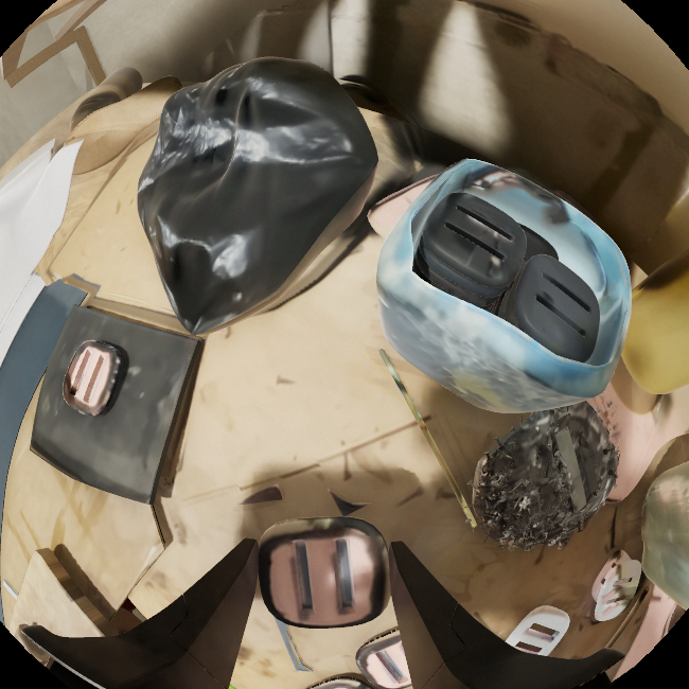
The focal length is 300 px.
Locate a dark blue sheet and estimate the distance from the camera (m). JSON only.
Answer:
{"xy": [31, 361], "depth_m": 0.145}

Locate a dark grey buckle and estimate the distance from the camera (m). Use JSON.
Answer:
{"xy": [462, 229], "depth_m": 0.113}

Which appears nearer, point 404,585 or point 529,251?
point 404,585

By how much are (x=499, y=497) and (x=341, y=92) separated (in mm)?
233

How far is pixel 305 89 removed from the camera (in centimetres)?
12.5

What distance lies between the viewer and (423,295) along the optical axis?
0.094 meters

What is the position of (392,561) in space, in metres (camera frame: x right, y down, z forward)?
(0.016, 0.069, 0.079)

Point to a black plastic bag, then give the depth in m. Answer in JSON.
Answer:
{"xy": [275, 195], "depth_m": 0.138}

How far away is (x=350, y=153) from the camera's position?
5.49 inches

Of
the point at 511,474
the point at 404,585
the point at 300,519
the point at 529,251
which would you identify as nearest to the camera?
the point at 404,585

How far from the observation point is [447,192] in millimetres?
136

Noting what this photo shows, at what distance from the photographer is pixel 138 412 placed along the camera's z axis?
0.443ft

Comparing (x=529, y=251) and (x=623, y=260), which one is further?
(x=529, y=251)

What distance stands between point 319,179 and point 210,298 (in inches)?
3.22

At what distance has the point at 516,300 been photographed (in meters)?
0.104

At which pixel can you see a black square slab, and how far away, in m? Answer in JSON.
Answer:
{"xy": [143, 427], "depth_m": 0.132}

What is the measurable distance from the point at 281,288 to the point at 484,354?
9.8 centimetres

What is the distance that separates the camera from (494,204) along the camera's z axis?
5.29 inches

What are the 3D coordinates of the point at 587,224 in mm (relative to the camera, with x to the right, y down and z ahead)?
(118, -57, 106)

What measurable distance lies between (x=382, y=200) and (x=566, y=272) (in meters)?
0.138

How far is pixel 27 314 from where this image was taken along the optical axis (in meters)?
0.158
